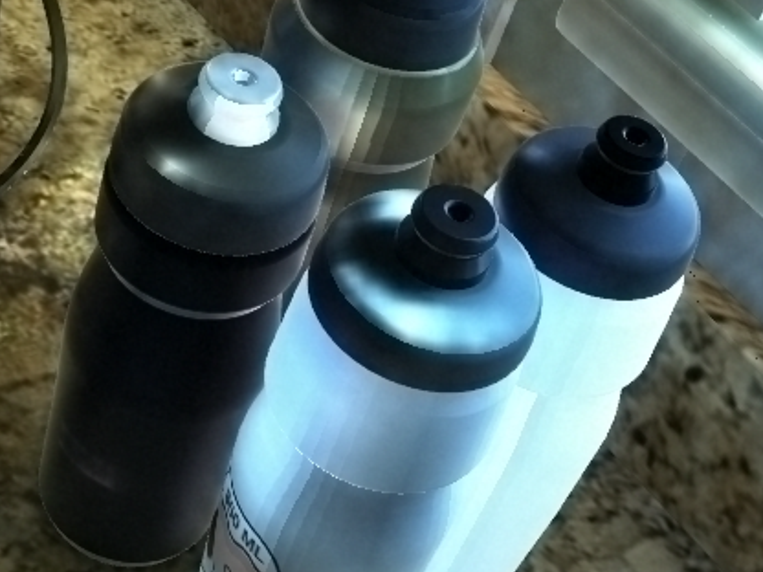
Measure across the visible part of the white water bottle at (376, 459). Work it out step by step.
Physical size ~ 7.3 cm
Endpoints: (251, 406), (461, 496)
Size in pixels = sqrt((461 - 251)**2 + (496 - 406)**2) = 228 px
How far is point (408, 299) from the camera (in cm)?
46.7
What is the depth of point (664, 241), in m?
0.519
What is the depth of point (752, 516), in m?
0.684
